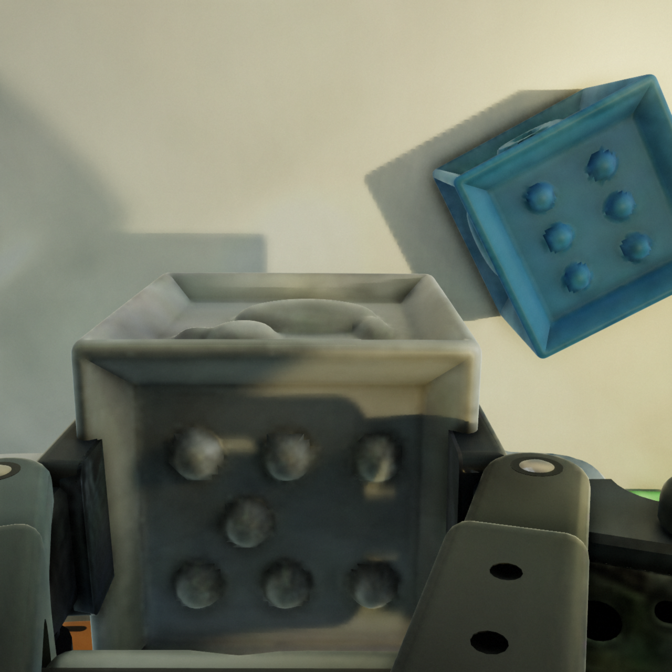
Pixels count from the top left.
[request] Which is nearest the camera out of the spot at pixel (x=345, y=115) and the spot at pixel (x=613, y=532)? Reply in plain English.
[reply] It looks like the spot at pixel (x=613, y=532) is nearer.
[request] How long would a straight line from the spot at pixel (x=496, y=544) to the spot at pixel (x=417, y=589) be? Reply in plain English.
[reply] Best guess: 5.5 cm.
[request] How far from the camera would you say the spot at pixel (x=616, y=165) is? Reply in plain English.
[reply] Roughly 19.7 cm.
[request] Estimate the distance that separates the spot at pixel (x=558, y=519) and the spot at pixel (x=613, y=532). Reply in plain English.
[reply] Close to 1.2 cm.
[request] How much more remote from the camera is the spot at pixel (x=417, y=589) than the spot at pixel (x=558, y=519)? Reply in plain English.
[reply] My estimate is 3.9 cm.
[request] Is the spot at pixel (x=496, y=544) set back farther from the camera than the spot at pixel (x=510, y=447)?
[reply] no
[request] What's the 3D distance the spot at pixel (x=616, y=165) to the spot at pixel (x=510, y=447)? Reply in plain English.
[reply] About 11.2 cm apart.
